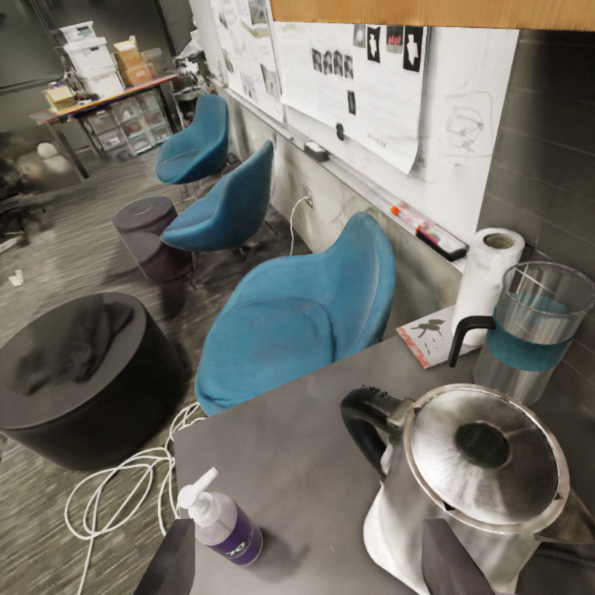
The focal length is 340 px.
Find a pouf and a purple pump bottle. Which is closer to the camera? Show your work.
Pouf: at (118, 366), depth: about 134.0 cm
Purple pump bottle: at (242, 540), depth: about 38.0 cm
Depths: 38.0 < 134.0
Closer: purple pump bottle
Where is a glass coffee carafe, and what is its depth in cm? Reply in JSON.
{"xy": [538, 342], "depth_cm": 41.8}
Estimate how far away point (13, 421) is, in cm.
123.4
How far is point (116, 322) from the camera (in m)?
1.525
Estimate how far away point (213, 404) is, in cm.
112.5
